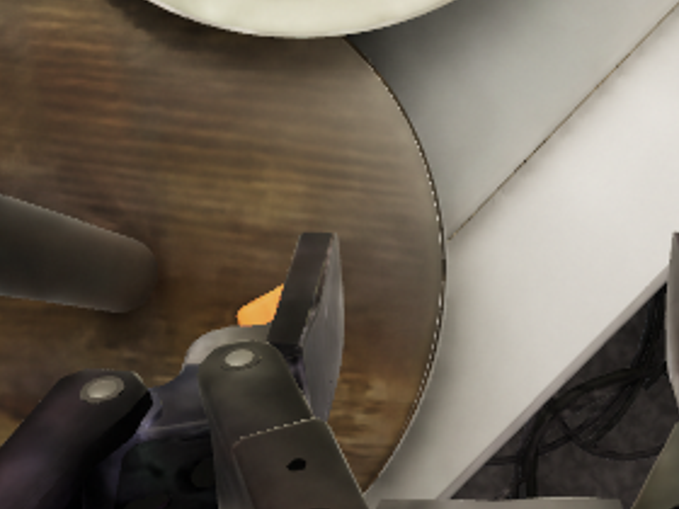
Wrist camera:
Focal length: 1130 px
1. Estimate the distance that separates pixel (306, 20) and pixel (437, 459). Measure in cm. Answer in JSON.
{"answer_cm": 12.1}
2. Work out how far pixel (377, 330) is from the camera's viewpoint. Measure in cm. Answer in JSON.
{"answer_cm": 29.1}
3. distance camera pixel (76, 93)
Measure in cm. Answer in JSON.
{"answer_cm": 30.9}
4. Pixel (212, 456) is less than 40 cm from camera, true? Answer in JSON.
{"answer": true}
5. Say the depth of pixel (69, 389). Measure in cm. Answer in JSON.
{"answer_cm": 16.2}
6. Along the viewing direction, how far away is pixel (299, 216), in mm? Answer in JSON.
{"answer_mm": 297}
